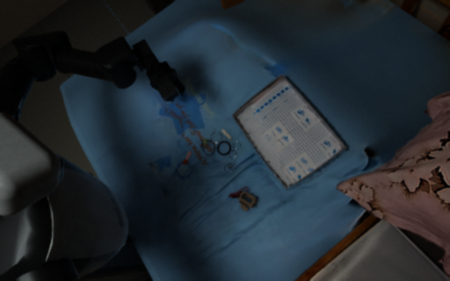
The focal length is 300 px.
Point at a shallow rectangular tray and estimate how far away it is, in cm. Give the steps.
Pixel: (291, 146)
Edge pixels: (256, 94), (317, 169)
Size in the image = sqrt((317 - 256)^2 + (169 - 94)^2) = 97 px
Real size ≈ 36.0 cm
Distance = focal length * real size / size in the image = 300 * 36.0 / 97 = 111.3 cm
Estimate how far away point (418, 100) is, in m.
1.16
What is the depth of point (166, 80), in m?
0.89
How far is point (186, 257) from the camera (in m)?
1.03
